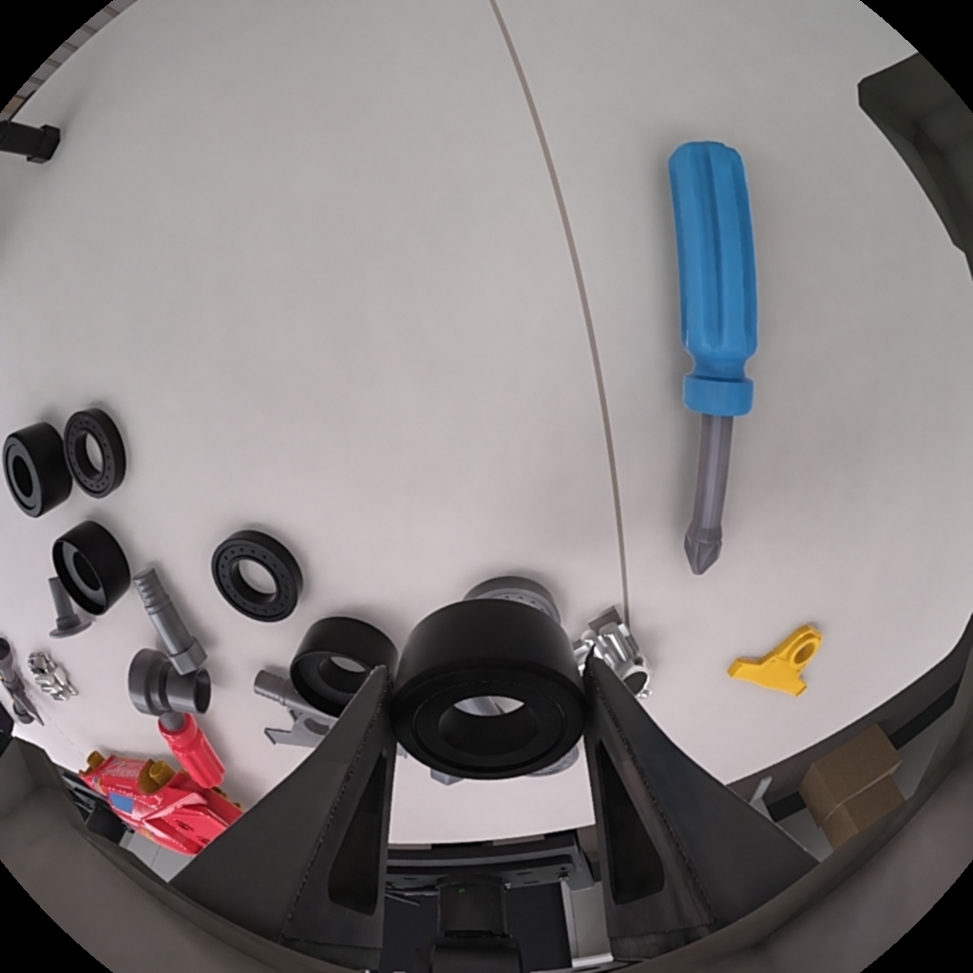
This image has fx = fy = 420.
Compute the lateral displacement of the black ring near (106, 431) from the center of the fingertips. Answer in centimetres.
It's 16.0 centimeters to the left.
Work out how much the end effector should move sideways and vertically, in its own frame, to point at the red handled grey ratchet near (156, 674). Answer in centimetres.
To center the red handled grey ratchet near (156, 674) on the tool axis, the gripper moves 17.2 centimeters to the left and 7.3 centimeters down.
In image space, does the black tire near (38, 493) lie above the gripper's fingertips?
Yes.
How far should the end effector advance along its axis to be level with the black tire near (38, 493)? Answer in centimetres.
Something like 4.2 centimeters.
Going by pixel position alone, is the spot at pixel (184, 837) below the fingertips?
Yes.
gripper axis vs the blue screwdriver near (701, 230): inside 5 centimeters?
No.
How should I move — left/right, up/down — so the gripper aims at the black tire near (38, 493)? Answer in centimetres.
Adjust 21.1 centimeters to the left and 2.8 centimeters up.
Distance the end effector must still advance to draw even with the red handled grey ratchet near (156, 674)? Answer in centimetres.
Estimated 3.0 centimeters.
